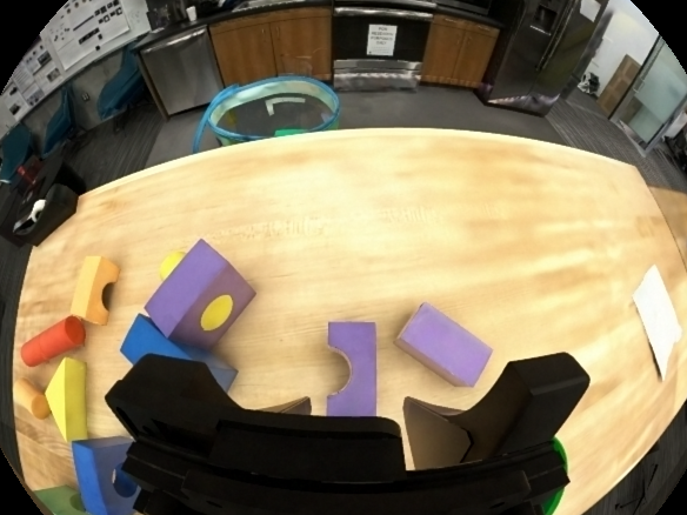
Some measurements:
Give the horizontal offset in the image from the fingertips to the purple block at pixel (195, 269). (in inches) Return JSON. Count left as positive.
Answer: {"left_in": 4.8}
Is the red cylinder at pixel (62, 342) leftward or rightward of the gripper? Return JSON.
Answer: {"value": "left"}
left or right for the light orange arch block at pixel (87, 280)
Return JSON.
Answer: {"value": "left"}
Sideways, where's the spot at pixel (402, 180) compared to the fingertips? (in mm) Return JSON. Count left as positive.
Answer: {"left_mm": -56}
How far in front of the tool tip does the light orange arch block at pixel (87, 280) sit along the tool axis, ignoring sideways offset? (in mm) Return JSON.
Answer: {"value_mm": 75}
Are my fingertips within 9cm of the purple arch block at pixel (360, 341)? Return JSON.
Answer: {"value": true}
